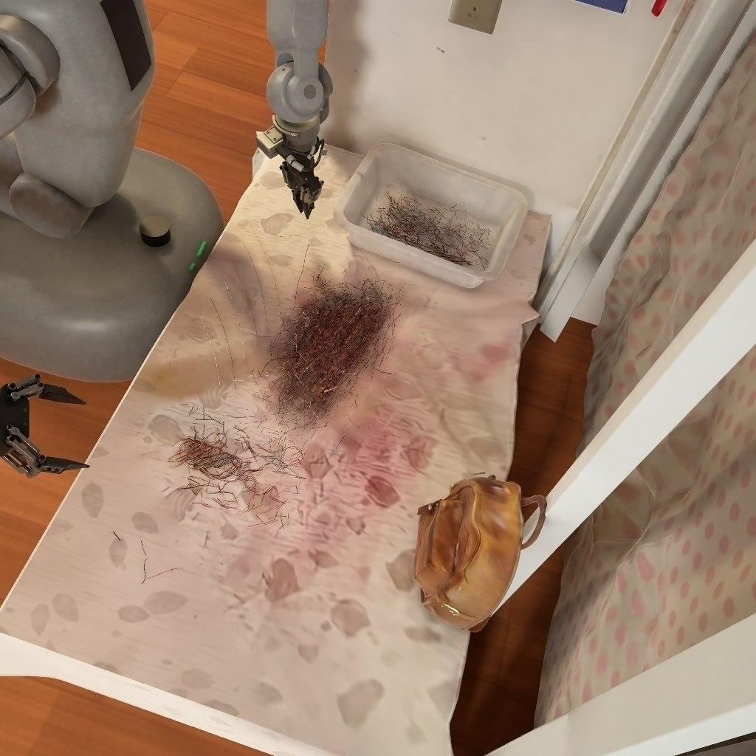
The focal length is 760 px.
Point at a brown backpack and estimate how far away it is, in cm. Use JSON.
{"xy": [475, 528], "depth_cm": 107.1}
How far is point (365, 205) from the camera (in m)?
1.621
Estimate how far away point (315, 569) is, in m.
1.194
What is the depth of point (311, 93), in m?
1.221
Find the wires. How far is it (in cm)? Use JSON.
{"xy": [401, 240], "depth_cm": 157.8}
